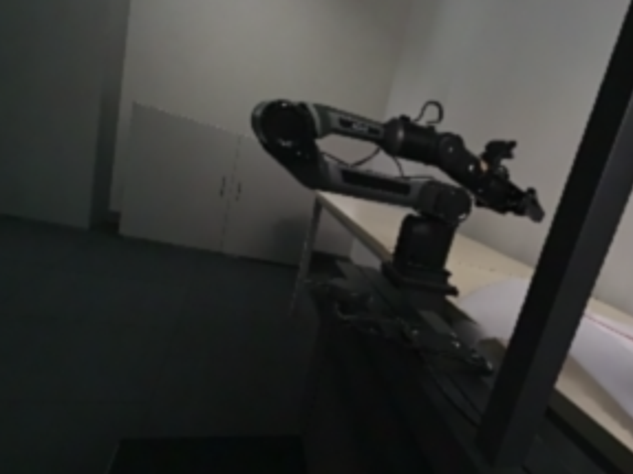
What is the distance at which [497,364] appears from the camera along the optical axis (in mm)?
573

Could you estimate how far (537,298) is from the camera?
0.781ft

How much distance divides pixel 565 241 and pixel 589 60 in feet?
5.177

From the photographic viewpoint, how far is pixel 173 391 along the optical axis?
1627mm

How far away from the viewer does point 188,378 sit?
67.95 inches

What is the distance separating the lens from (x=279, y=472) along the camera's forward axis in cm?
68.1

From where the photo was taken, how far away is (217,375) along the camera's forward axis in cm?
176.5

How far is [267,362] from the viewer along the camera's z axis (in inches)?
75.83

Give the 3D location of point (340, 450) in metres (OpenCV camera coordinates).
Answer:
(0.041, 0.296, 0.540)

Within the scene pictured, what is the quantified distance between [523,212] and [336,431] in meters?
0.474

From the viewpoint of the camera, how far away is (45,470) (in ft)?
4.011

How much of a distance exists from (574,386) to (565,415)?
53 mm

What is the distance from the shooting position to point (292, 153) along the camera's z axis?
591 mm

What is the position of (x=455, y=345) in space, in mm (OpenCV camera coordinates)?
(167, 129, 440)

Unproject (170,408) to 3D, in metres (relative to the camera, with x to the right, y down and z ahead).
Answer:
(-0.426, 0.596, 1.522)
